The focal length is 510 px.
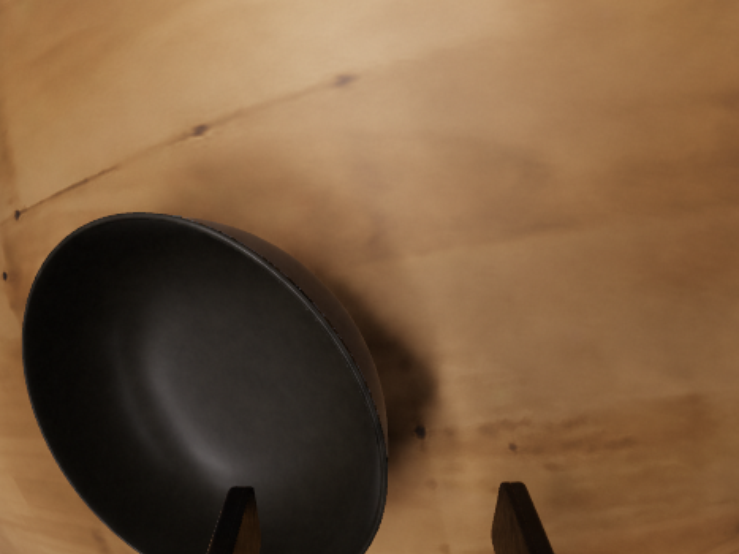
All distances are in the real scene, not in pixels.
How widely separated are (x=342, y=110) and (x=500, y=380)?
0.128m

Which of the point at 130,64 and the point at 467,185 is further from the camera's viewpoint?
the point at 130,64

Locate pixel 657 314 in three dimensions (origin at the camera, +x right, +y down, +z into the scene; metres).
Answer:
(0.115, 0.013, 0.181)

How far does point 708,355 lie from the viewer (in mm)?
178

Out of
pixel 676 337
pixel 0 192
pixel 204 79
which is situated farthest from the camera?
pixel 0 192

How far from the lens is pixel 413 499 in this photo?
0.760 feet

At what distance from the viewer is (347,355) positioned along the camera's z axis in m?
0.145

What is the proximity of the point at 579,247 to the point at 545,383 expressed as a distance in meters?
0.059

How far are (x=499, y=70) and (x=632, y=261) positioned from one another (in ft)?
0.290

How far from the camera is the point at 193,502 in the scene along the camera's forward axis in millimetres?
233

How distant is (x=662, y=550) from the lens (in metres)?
0.204

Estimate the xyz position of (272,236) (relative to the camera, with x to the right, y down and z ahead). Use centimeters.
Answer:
(-4.1, -1.8, 21.6)

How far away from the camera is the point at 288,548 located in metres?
0.206

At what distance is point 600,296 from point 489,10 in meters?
0.118

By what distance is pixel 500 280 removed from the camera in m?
0.195

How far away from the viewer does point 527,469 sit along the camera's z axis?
212 mm

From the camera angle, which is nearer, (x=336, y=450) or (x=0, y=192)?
(x=336, y=450)
